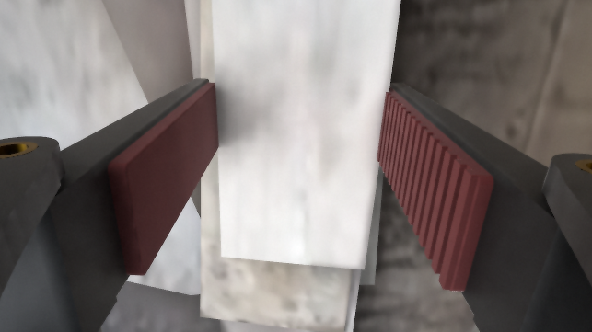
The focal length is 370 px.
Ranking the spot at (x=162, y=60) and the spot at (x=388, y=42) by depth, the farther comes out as the spot at (x=162, y=60).
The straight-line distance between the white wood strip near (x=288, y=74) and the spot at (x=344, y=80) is 17 millimetres.
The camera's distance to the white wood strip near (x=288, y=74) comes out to 112 millimetres.
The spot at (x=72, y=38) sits 130 millimetres from the camera.
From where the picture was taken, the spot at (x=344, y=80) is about 111 millimetres away.
